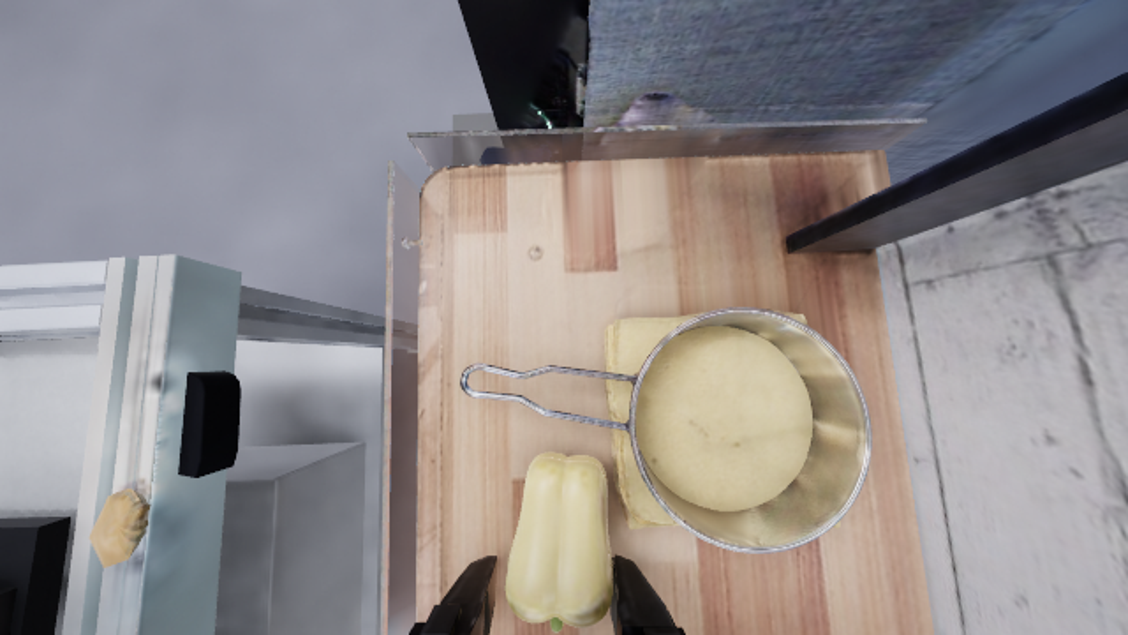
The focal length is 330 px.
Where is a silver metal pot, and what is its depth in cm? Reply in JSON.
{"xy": [834, 380], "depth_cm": 14.9}
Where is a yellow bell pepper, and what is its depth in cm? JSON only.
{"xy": [549, 551], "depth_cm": 13.0}
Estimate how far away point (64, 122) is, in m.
0.796
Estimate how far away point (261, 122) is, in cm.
78.6
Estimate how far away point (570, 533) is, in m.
0.132
